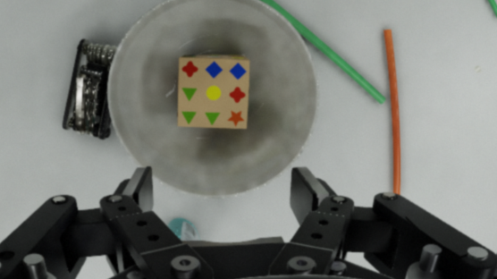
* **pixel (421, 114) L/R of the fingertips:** right
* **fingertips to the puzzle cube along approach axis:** 10 cm
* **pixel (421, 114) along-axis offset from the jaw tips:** 16 cm
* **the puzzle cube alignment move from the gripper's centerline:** left 1 cm, then up 4 cm
